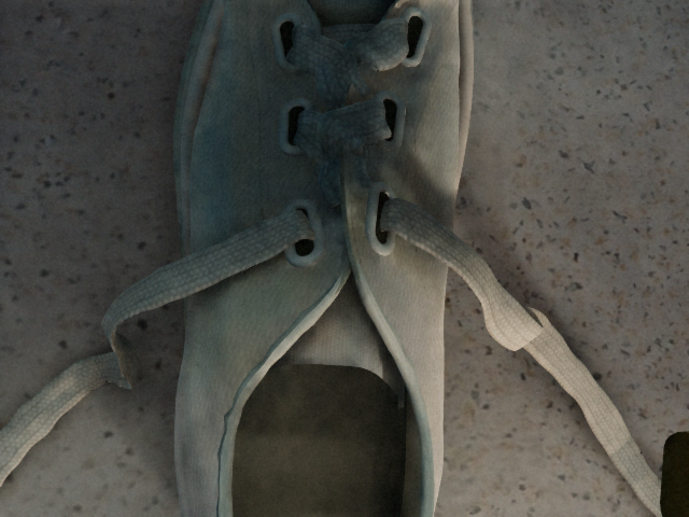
If I'm looking through this camera, how far away is the shoelace at (410, 219)? Reply in plain English.
=> As far as I can tell, the shoelace at (410, 219) is 139 mm from the camera.
Give the horizontal offset in the image from the fingertips to the shoelace at (410, 219). Reply in plain English.
=> The sideways correction needed to align the end effector with the shoelace at (410, 219) is 22 mm right.
How far apart are the jaw tips and the spot at pixel (242, 458)? Reply in plain English.
=> Distance from the claw tips to the spot at pixel (242, 458) is estimated at 102 mm.
Where does the shoelace at (410, 219) lie vertically with respect to the gripper's line of approach, according to the wrist camera? Reply in plain English.
=> Looking through the wrist camera, the vertical separation between the gripper's forward line and the shoelace at (410, 219) is 36 mm up.
Quick one: gripper-relative move to the spot at pixel (524, 42), all three components? Reply in plain English.
=> The TCP reaches the spot at pixel (524, 42) after a tool-frame translation of 80 mm right, 105 mm up and 162 mm forward.
From the gripper's perspective, how far above or below its aim is the spot at pixel (405, 66)? Reply in plain English.
=> The TCP, moving up or down in the tool frame to center on the spot at pixel (405, 66), needs to go 79 mm up.
Could you tell me how far to the left or right the spot at pixel (405, 66) is from the fingers? Reply in plain English.
=> I need to move sideways to line up with the spot at pixel (405, 66), and the move is 23 mm right.
